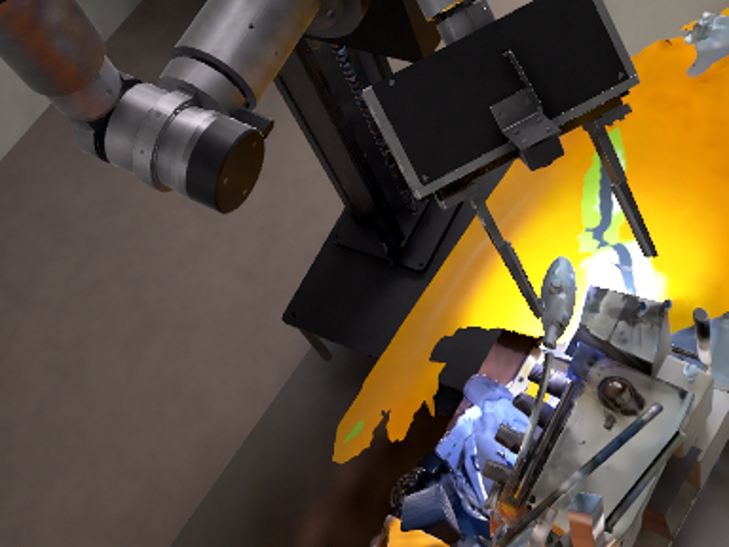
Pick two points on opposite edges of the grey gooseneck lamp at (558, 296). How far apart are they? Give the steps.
True size ≈ 7.2 cm
Opposite edges: (558, 256), (558, 337)
Apparent size = 337 − 256 = 81 px
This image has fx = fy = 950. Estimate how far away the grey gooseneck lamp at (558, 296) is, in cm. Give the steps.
Distance from the camera = focal length × true size / apparent size = 950 × 7.2 / 81 = 84.4 cm
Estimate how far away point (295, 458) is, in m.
1.89
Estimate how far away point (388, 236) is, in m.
1.58
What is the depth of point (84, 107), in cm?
72.6
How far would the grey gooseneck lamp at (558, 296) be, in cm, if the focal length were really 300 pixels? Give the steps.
Distance from the camera = focal length × true size / apparent size = 300 × 7.2 / 81 = 26.7 cm
